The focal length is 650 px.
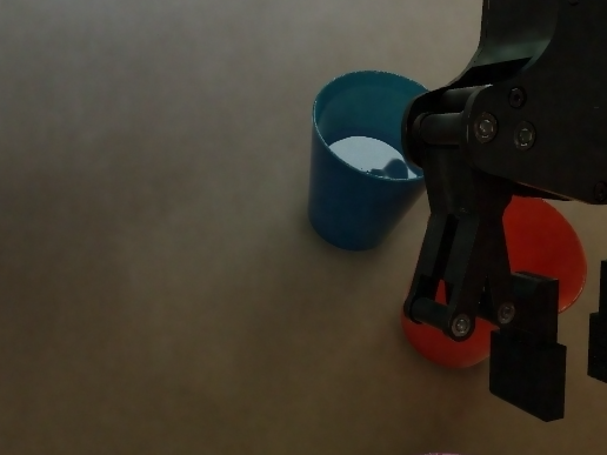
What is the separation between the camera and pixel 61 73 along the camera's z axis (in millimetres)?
424

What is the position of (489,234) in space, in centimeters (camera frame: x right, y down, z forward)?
(4.0, 0.2, 14.1)

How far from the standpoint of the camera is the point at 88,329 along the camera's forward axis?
0.33 metres

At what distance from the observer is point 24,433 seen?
295mm

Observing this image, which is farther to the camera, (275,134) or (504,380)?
(275,134)

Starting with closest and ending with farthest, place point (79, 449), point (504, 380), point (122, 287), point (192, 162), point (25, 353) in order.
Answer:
point (504, 380) → point (79, 449) → point (25, 353) → point (122, 287) → point (192, 162)

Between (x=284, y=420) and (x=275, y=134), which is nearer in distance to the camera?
(x=284, y=420)

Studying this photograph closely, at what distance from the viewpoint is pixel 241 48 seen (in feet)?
1.52

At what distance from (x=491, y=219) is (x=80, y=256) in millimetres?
265

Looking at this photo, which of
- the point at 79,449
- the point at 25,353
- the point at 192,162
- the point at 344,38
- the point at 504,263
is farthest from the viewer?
the point at 344,38

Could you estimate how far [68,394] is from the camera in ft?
1.01

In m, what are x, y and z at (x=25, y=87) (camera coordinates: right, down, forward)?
(-0.176, -0.089, 0.412)

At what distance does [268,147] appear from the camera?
0.42 metres

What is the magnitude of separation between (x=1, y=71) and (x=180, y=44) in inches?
4.65

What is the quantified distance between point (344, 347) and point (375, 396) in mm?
30

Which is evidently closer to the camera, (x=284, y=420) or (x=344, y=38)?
(x=284, y=420)

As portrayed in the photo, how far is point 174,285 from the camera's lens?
1.149 ft

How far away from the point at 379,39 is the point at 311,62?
63 mm

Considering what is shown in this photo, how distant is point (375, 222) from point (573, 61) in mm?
211

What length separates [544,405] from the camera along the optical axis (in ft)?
0.50

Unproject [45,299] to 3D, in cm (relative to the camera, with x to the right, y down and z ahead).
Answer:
(-13.3, 3.7, 33.4)

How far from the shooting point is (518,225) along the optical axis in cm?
33.1

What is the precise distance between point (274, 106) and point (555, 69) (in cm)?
31.1
